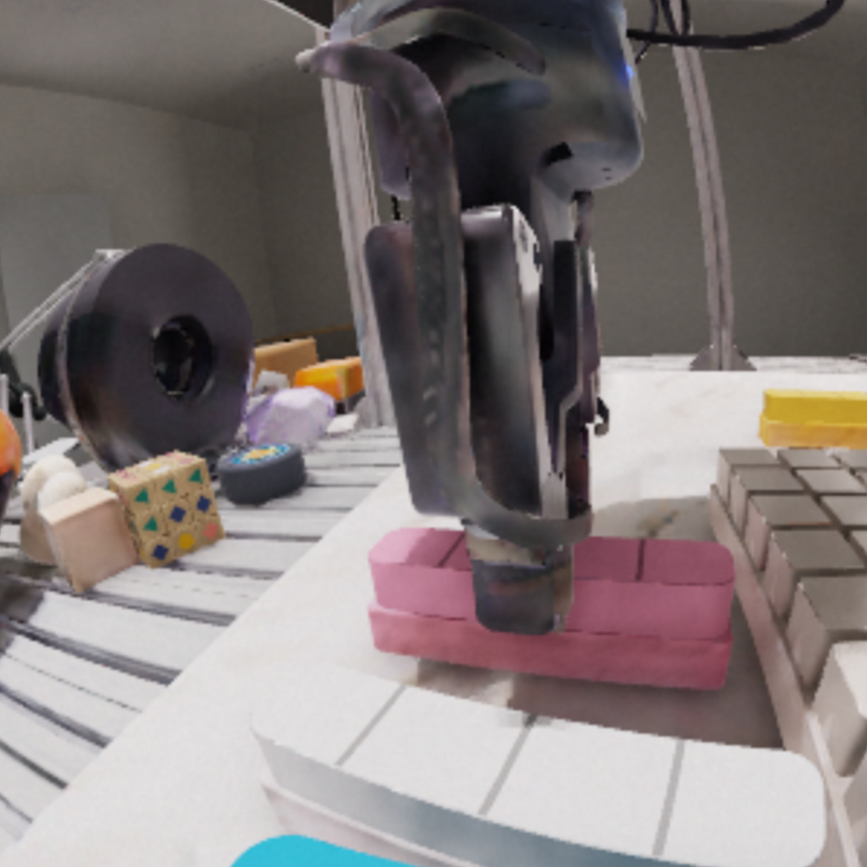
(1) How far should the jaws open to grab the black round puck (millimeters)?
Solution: 64 mm
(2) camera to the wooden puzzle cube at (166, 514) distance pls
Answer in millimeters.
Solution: 304 mm
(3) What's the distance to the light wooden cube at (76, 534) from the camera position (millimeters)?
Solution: 279 mm
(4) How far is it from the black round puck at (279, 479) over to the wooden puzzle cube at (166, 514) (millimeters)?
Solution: 101 mm
